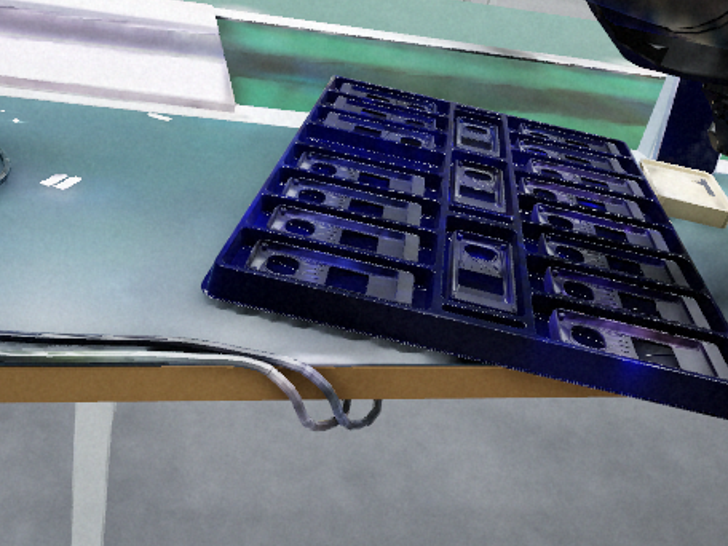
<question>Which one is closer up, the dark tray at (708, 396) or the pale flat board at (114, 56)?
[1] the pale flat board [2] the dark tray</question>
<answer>2</answer>
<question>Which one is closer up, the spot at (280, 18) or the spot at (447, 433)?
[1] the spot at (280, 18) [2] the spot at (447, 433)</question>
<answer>1</answer>
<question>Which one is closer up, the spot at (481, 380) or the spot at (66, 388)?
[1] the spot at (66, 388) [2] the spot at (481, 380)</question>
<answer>1</answer>
